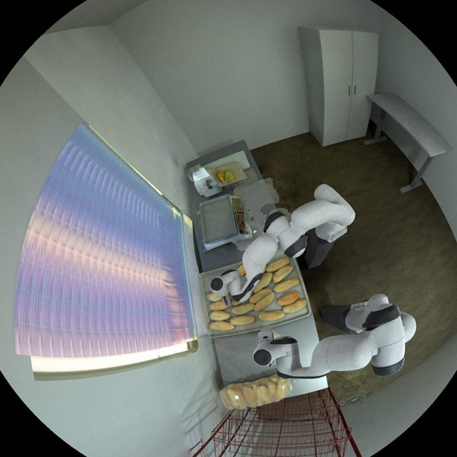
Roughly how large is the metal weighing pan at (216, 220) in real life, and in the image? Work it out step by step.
Actual size ~ 24.0 cm
Edge pixels: (201, 222), (233, 215)
Size in the image = sqrt((233 - 201)**2 + (222 - 215)**2) = 33 px
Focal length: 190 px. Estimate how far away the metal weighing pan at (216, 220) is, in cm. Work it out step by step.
Distance from the camera = focal length * actual size / size in the image = 190 * 24.0 / 33 = 138.2 cm
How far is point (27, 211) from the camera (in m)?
0.330
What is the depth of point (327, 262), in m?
1.839
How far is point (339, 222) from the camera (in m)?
0.769
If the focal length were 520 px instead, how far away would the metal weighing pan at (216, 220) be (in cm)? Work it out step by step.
Distance from the camera = focal length * actual size / size in the image = 520 * 24.0 / 33 = 378.2 cm
